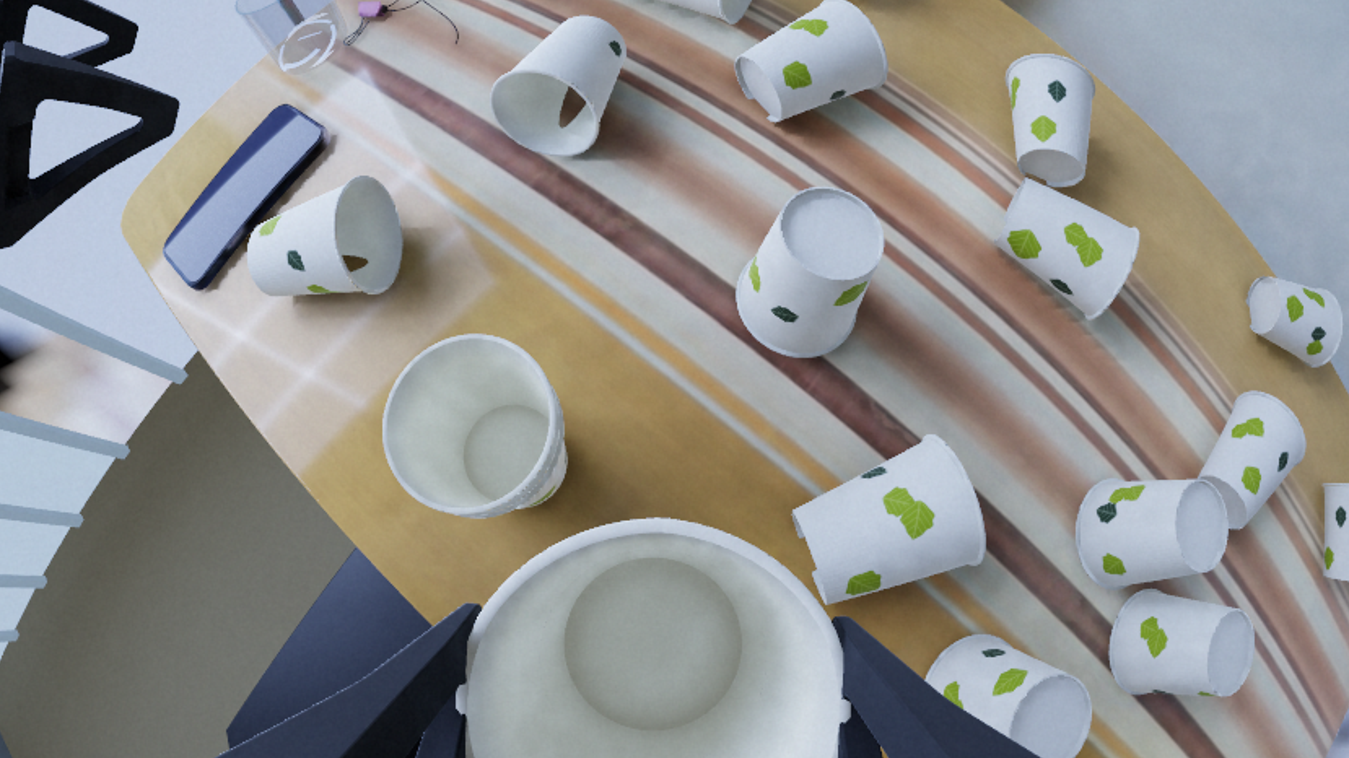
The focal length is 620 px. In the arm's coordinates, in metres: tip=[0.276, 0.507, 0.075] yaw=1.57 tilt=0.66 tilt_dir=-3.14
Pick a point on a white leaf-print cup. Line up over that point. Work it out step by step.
White leaf-print cup: pixel (848, 51)
Where the gripper would land: (657, 608)
Error right in the picture ≈ 0.111 m
Error up in the picture ≈ 0.326 m
Picture right, in the arm's axes = (cos(yaw), sin(yaw)) = (cos(1.57), sin(1.57)) = (0.001, 1.000)
Picture up, in the arm's axes = (-sin(yaw), cos(yaw)) = (-1.000, 0.001)
Move = error right * picture right + error up * picture up = 0.111 * (0.001, 1.000) + 0.326 * (-1.000, 0.001) = (-0.326, 0.111) m
Target = tip + move = (0.276, 0.507) + (-0.326, 0.111) = (-0.050, 0.618) m
Distance to move = sqrt((-0.326)^2 + 0.111^2) = 0.344 m
Already lined up (within 0.02 m)? 0.344 >= 0.02, so no
